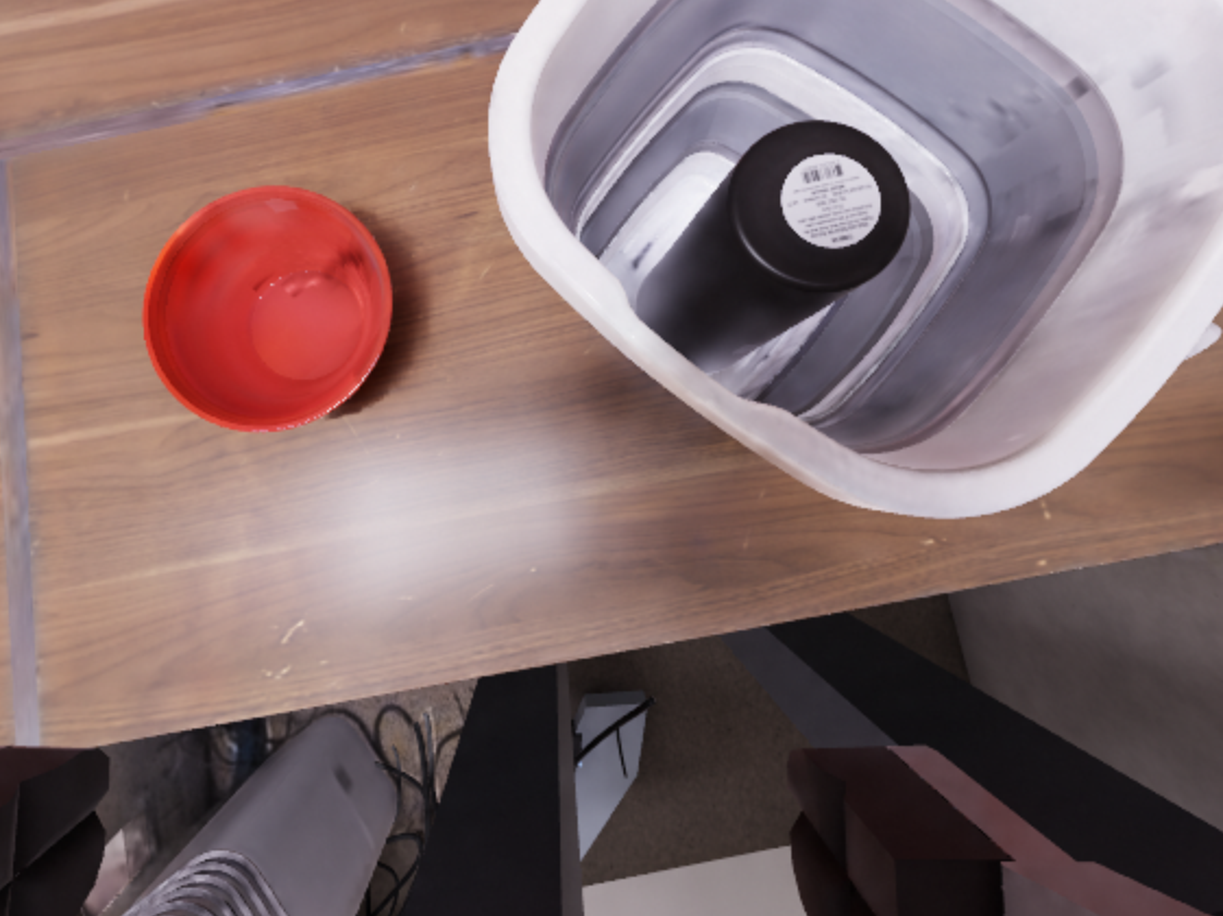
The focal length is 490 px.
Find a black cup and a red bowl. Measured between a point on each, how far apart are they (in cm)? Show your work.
Black cup: at (829, 236), depth ≈ 18.8 cm
Red bowl: at (269, 271), depth ≈ 36.1 cm
Offset across the image ≈ 31.3 cm
Depth offset = 36.1 − 18.8 = 17.3 cm
Straight-line distance = √(offset across the image² + depth offset²) = √(31.3² + 17.3²) = 35.8 cm
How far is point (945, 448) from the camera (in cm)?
17.5
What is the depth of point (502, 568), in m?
0.346
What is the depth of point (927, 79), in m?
0.239
